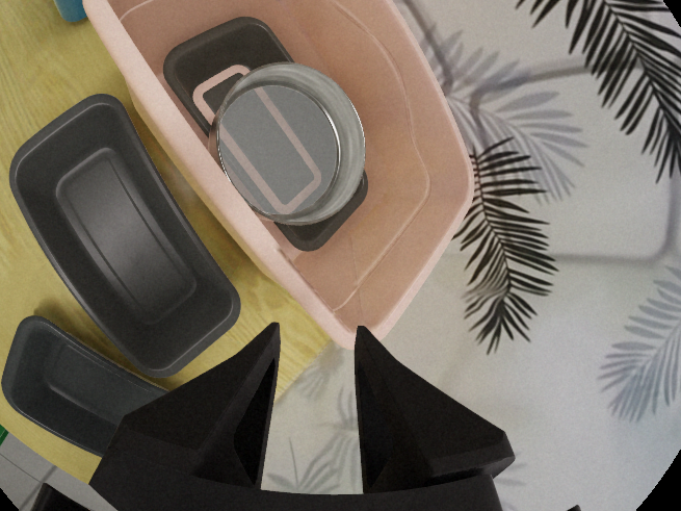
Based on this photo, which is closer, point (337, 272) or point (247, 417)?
point (247, 417)

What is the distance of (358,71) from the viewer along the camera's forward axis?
0.775ft

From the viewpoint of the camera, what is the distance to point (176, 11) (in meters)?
0.135

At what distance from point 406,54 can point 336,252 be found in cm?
21.1

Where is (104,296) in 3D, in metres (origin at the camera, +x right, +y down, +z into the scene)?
(-0.221, 0.042, 0.200)

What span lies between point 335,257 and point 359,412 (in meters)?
0.213

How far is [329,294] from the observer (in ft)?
0.849

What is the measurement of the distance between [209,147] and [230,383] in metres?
0.213

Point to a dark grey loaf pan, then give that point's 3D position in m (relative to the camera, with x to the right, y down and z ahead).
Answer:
(67, 394), at (-0.301, 0.165, 0.183)

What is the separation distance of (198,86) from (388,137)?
0.702 feet

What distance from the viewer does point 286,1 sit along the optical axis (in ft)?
0.663

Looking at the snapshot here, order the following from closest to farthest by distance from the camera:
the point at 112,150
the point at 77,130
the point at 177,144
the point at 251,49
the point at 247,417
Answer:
the point at 247,417 → the point at 177,144 → the point at 77,130 → the point at 112,150 → the point at 251,49

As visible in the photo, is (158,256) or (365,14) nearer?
(365,14)

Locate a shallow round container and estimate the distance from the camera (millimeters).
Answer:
[279, 129], 249 millimeters

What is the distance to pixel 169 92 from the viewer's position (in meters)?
0.219

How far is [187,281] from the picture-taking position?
26.9cm

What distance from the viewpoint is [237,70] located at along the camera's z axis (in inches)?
10.14

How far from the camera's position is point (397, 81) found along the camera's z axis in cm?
22.4

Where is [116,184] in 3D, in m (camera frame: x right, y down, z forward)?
(-0.217, -0.066, 0.208)
